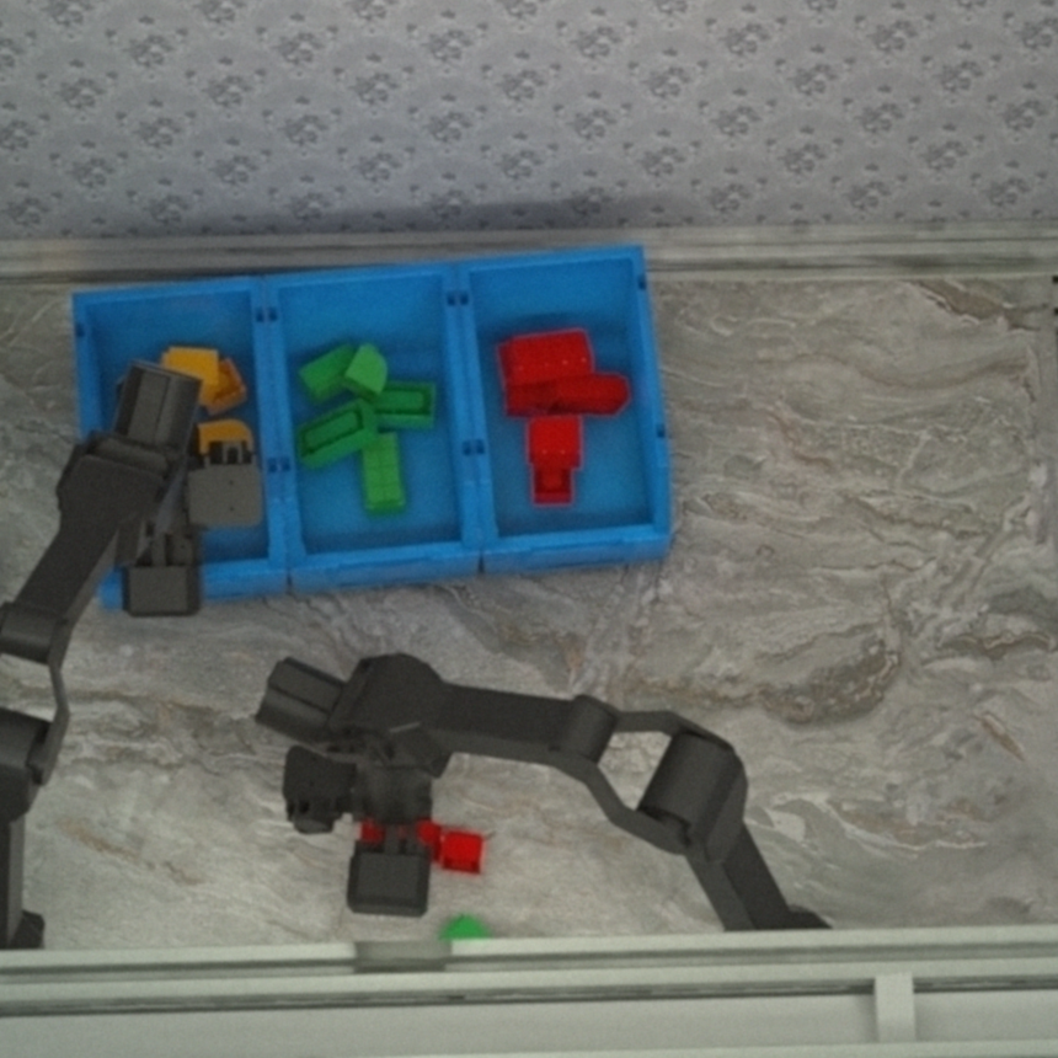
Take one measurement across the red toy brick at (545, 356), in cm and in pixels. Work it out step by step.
Real size ~ 6.7 cm
Endpoints: (508, 362), (590, 351)
Size in the image = sqrt((590 - 508)**2 + (362 - 351)**2) = 83 px
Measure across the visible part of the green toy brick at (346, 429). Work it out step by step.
Real size ~ 6.9 cm
Endpoints: (297, 452), (375, 416)
Size in the image = sqrt((375 - 297)**2 + (452 - 416)**2) = 86 px
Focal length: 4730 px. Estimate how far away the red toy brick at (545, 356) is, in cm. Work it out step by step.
Depth = focal length * real size / size in the image = 4730 * 6.7 / 83 = 381.8 cm
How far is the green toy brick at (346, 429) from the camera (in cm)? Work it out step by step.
Depth = focal length * real size / size in the image = 4730 * 6.9 / 86 = 379.5 cm
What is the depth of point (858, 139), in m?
3.812
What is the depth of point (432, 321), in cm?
383.3
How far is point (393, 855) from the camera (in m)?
3.545
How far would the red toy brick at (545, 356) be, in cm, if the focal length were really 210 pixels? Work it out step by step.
Depth = focal length * real size / size in the image = 210 * 6.7 / 83 = 17.0 cm
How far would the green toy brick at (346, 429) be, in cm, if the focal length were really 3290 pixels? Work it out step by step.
Depth = focal length * real size / size in the image = 3290 * 6.9 / 86 = 264.0 cm
